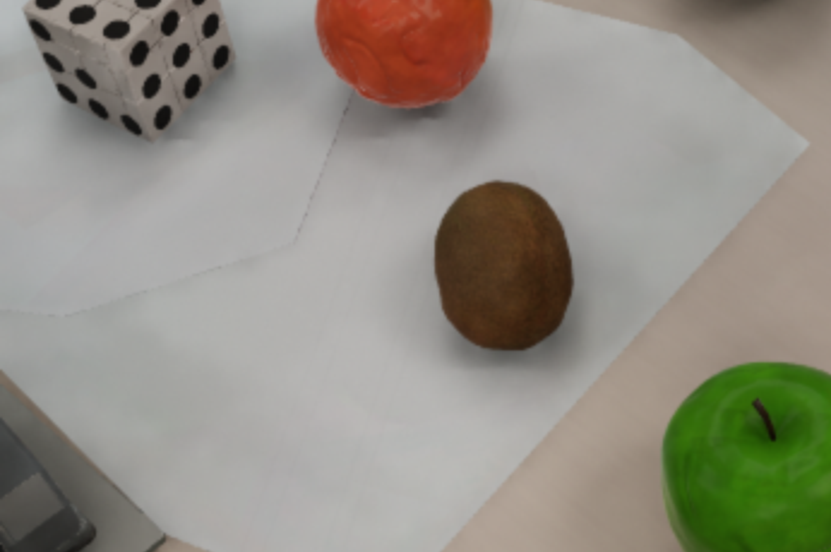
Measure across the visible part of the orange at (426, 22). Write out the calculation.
True span ≈ 7.6 cm
Endpoints: (315, 22), (492, 22)
Apparent span = 492 − 315 = 177 px
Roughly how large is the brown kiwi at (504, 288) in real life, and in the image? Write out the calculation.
True span ≈ 6.7 cm
Endpoints: (504, 182), (504, 349)
Apparent span = 349 − 182 = 167 px
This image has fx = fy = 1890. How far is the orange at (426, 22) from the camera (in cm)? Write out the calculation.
Distance = focal length × true span / apparent span = 1890 × 7.6 / 177 = 81.2 cm
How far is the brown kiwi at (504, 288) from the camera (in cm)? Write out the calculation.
Distance = focal length × true span / apparent span = 1890 × 6.7 / 167 = 75.8 cm
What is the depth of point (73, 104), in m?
0.86
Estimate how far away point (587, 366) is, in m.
0.76
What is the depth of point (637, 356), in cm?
76.2
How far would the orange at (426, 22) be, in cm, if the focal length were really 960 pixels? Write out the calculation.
Distance = focal length × true span / apparent span = 960 × 7.6 / 177 = 41.2 cm
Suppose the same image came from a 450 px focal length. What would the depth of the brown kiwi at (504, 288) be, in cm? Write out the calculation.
Distance = focal length × true span / apparent span = 450 × 6.7 / 167 = 18.1 cm
